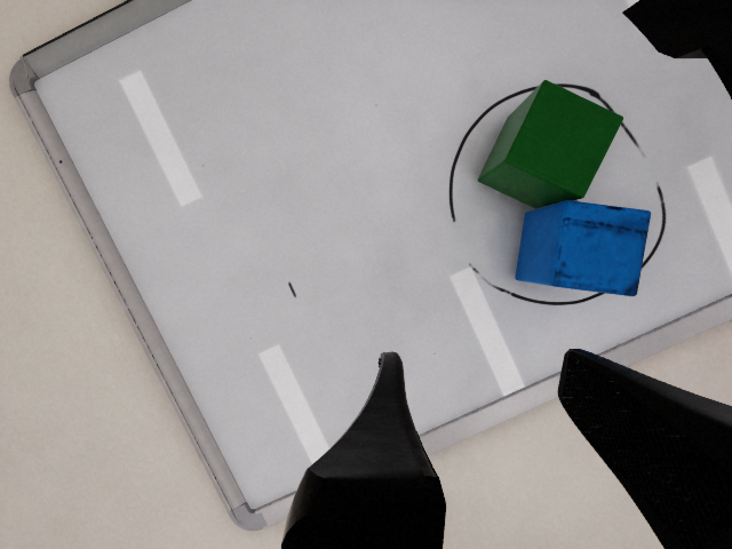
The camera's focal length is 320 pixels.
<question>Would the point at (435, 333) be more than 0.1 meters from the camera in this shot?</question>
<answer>yes</answer>
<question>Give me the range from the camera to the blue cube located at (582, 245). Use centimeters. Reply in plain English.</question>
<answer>Relative to the camera, the blue cube located at (582, 245) sits at a depth of 17.8 centimeters.</answer>
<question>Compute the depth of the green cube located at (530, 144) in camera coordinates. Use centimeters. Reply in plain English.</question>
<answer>From the viewpoint of this photo, the green cube located at (530, 144) is 17.5 centimeters away.</answer>
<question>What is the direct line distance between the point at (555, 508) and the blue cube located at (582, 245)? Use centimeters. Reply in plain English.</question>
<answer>The 3D distance between the point at (555, 508) and the blue cube located at (582, 245) comes to 21.2 centimeters.</answer>
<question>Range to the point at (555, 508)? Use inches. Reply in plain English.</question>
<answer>In this image, the depth of the point at (555, 508) is roughly 9.9 inches.</answer>
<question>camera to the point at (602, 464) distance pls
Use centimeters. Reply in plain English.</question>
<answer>Relative to the camera, the point at (602, 464) sits at a depth of 24.9 centimeters.</answer>
